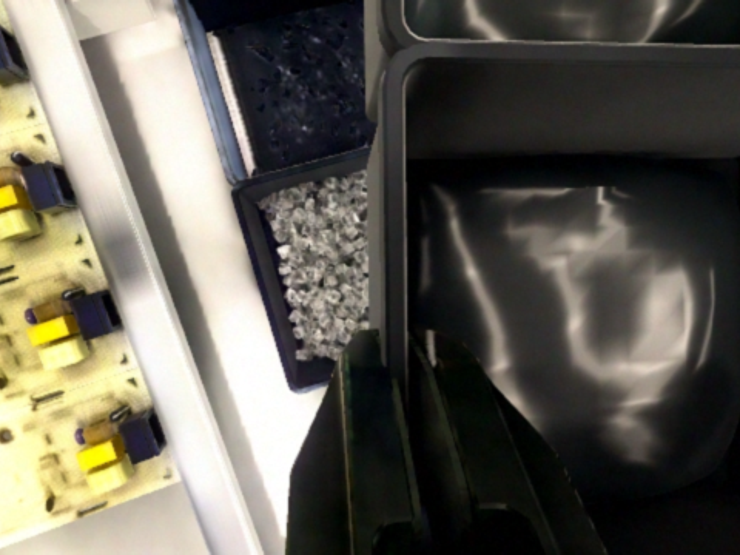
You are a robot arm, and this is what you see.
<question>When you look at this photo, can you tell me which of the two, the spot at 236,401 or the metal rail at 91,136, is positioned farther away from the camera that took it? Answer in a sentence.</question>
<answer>Of the spot at 236,401 and the metal rail at 91,136, the more distant from the viewpoint is the spot at 236,401.</answer>
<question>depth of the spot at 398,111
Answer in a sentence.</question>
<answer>The camera sees the spot at 398,111 at a depth of 7.4 cm.</answer>
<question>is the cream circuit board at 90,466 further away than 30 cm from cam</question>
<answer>Nope</answer>
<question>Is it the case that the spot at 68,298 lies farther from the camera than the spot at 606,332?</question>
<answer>Yep</answer>
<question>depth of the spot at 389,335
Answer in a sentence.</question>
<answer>The distance between the lens and the spot at 389,335 is 7.6 cm.</answer>
